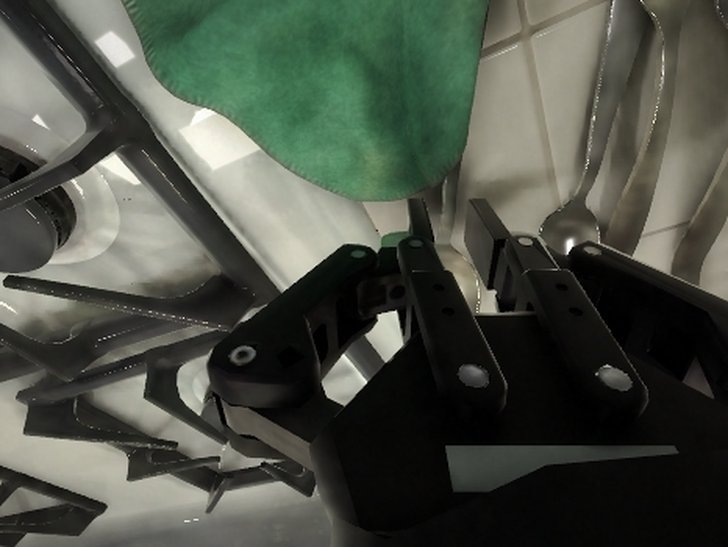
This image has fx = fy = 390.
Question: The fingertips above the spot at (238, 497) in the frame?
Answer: Yes.

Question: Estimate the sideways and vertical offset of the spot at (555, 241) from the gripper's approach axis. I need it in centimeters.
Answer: Right 5.5 cm / down 1.6 cm.

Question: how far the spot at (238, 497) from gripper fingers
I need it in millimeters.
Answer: 448 mm.

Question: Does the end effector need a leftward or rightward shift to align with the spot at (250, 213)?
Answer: Left.

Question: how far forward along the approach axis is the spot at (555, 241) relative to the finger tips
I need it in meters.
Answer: 0.008 m.

